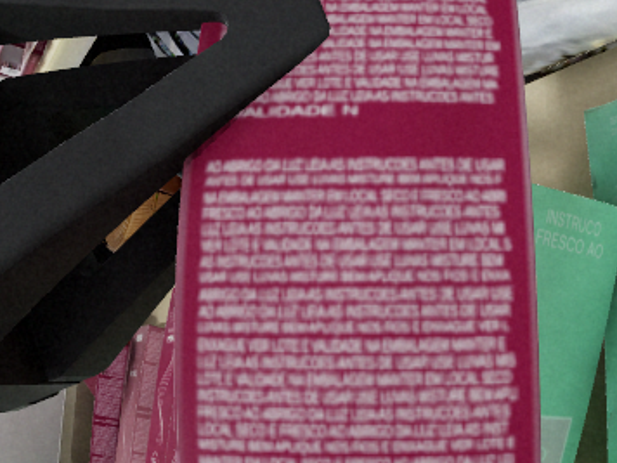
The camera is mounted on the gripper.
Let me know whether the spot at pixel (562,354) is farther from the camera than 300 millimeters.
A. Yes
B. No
B
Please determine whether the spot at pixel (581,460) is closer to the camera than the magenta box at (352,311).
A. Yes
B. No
B
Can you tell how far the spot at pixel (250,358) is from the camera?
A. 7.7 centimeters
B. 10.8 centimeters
A
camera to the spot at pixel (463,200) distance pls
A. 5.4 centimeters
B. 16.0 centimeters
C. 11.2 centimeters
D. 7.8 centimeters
D
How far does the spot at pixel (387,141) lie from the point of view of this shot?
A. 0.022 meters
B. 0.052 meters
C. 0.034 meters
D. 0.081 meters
D
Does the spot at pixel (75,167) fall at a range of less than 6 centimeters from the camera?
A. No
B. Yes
A
